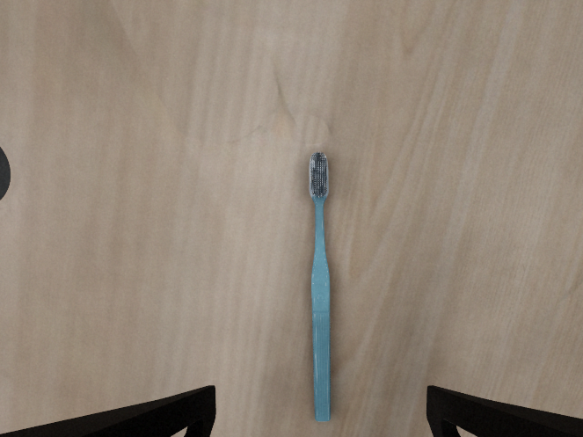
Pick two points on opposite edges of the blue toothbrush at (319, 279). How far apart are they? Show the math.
Real size ≈ 18.2 cm
Edge pixels: (318, 152), (321, 421)
Apparent size = √((321 − 318)² + (421 − 152)²) = 269 px
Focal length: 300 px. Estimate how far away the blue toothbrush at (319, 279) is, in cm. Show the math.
Distance from the camera = focal length × real size / apparent size = 300 × 18.2 / 269 = 20.3 cm
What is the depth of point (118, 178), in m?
0.20
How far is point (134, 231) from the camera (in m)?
0.20
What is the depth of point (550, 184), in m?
0.20
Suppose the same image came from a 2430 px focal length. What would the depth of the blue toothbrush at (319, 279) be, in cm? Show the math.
Distance from the camera = focal length × real size / apparent size = 2430 × 18.2 / 269 = 164.4 cm
